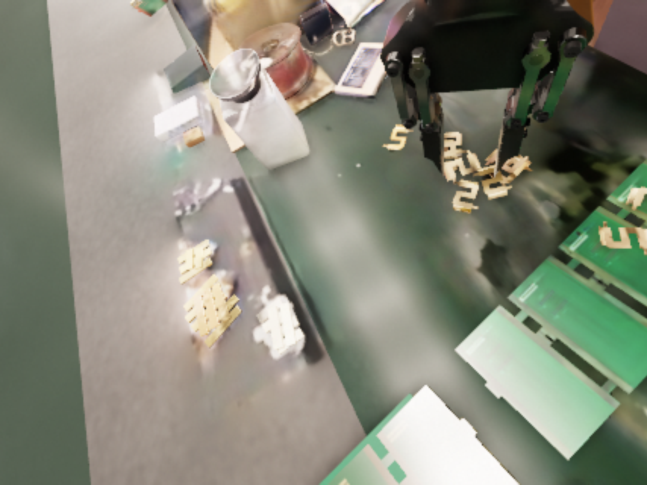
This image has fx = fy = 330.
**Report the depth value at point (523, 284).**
About 224 millimetres

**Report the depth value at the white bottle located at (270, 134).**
About 307 millimetres

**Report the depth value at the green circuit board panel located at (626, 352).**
About 190 millimetres

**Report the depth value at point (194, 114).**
About 412 millimetres

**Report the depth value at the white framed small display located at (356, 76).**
About 358 millimetres

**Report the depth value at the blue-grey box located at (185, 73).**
About 454 millimetres

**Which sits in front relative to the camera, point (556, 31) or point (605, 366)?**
Point (556, 31)

